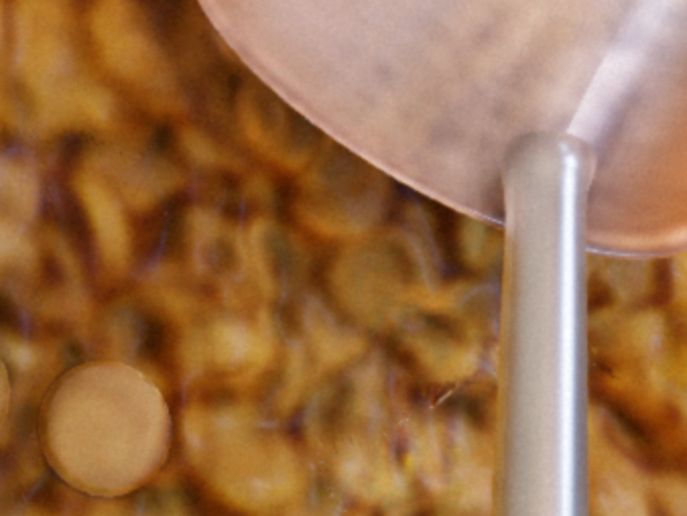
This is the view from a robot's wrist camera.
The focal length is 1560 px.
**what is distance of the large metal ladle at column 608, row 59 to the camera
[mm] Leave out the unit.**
274

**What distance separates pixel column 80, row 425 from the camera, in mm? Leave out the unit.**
317

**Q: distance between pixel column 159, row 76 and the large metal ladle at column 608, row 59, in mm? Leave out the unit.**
100

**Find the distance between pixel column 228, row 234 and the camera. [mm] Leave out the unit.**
340

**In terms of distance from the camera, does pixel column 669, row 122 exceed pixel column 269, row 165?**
No.

